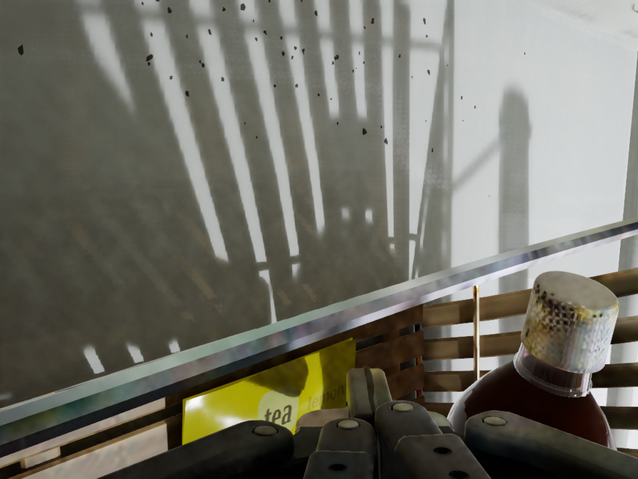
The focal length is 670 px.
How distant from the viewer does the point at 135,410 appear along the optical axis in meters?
0.172

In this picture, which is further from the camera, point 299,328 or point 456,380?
point 456,380

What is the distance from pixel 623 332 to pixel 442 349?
0.062 meters

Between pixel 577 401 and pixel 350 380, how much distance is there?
68 mm

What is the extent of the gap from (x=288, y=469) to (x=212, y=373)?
7.8 centimetres

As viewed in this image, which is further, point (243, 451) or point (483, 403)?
point (483, 403)

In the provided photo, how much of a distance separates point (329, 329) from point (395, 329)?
16.1cm

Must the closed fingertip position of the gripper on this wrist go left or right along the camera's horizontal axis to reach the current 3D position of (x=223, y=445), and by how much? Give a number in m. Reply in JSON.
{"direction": "left", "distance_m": 0.032}

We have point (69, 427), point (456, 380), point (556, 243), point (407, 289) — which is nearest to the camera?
point (69, 427)

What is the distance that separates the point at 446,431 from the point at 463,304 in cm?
9.7

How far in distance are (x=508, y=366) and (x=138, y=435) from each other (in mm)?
110

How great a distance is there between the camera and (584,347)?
0.615ft

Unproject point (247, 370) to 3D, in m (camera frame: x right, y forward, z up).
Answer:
(-0.021, 0.196, -0.038)

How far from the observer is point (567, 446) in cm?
13.0

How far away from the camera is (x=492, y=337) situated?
243mm

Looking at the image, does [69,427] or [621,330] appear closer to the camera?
[69,427]

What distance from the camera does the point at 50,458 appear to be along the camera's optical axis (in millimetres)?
159

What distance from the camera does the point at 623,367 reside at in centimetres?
22.9

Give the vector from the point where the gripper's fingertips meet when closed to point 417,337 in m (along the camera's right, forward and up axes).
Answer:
(0.023, 0.052, 0.009)

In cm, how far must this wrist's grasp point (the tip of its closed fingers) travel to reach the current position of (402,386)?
5.4

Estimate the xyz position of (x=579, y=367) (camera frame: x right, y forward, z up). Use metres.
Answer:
(0.073, 0.189, -0.036)

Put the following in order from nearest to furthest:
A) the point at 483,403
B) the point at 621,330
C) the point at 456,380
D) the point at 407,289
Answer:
the point at 407,289 < the point at 483,403 < the point at 621,330 < the point at 456,380

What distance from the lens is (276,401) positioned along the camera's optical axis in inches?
7.61

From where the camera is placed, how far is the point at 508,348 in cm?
24.2

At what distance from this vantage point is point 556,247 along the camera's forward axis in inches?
4.59

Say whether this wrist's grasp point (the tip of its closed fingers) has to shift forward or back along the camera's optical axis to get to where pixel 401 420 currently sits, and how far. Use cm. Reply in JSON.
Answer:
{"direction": "back", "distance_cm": 5.1}

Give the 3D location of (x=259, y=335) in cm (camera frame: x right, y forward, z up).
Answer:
(-0.6, 7.3, -1.0)
